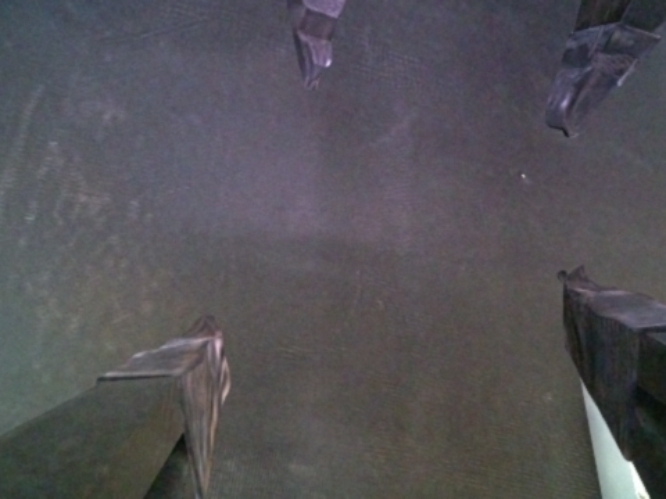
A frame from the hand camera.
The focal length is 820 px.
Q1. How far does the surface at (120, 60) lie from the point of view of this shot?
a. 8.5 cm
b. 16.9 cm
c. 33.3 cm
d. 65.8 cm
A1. c. 33.3 cm

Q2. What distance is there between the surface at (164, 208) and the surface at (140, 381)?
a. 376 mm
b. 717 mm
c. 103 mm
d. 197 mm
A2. d. 197 mm

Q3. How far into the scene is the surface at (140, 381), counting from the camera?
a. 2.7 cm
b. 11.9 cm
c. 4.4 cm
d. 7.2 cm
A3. b. 11.9 cm

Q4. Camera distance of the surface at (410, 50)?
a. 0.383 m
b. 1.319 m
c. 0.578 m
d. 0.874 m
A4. a. 0.383 m

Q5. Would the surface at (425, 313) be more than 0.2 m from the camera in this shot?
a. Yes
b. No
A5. a. Yes

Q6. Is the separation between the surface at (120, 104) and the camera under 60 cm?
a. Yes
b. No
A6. a. Yes

